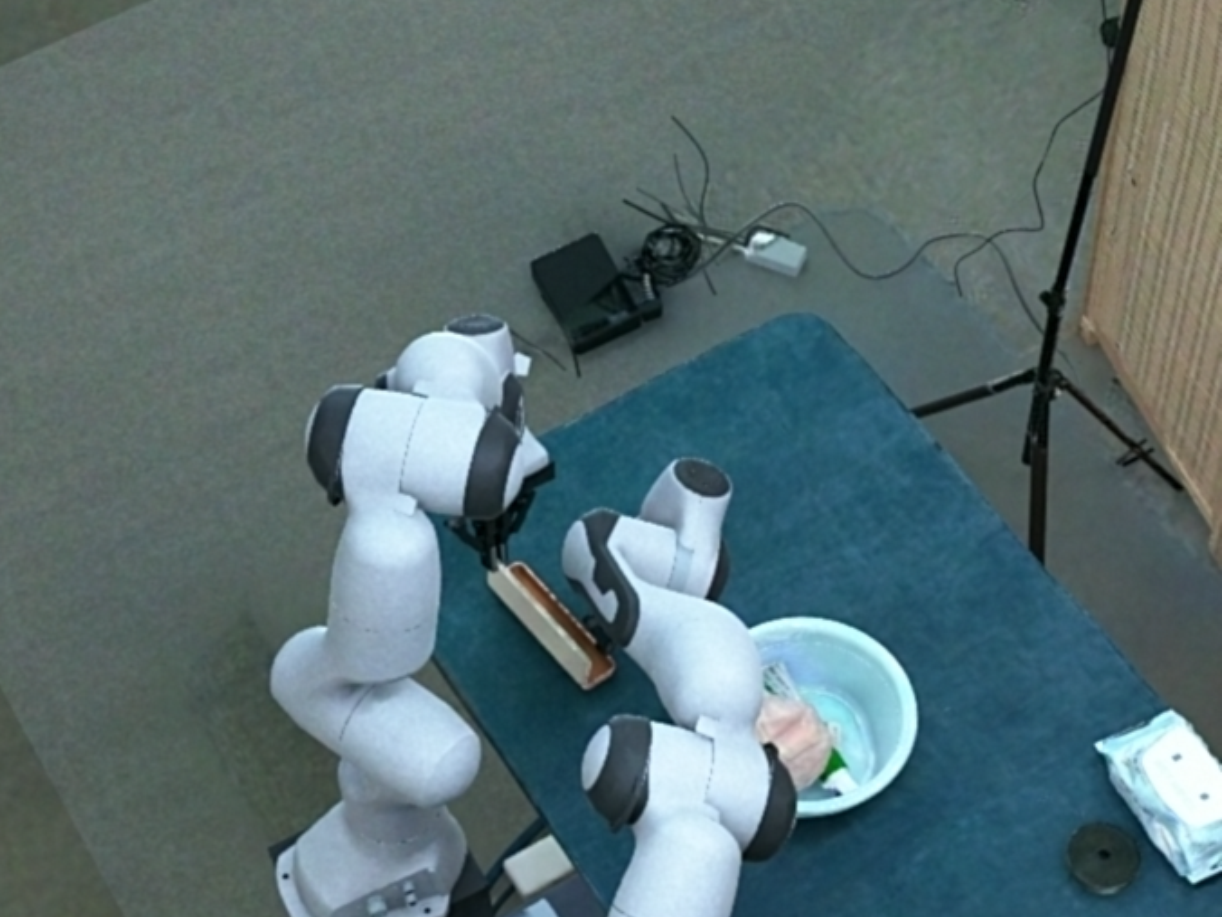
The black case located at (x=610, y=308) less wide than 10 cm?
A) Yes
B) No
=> B
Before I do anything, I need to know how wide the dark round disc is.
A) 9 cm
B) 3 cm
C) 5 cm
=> A
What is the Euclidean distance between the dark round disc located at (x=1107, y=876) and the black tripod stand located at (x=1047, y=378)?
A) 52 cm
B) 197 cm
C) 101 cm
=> C
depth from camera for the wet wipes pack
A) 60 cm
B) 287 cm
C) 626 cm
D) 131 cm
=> B
